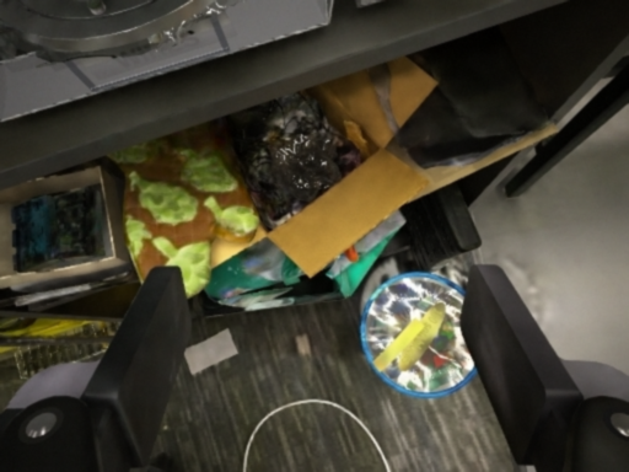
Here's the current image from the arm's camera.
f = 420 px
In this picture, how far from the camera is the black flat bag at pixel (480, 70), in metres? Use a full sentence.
The range from the camera to the black flat bag at pixel (480, 70) is 0.588 metres.
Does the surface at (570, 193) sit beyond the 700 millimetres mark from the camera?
yes
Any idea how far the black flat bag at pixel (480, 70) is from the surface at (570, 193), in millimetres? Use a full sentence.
Measured point to point, the black flat bag at pixel (480, 70) and the surface at (570, 193) are 996 millimetres apart.
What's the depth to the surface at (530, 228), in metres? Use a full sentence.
The estimated depth of the surface at (530, 228) from the camera is 1.365 metres.
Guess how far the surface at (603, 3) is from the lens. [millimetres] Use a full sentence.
The distance between the lens and the surface at (603, 3) is 439 millimetres.
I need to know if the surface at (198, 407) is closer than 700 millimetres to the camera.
no
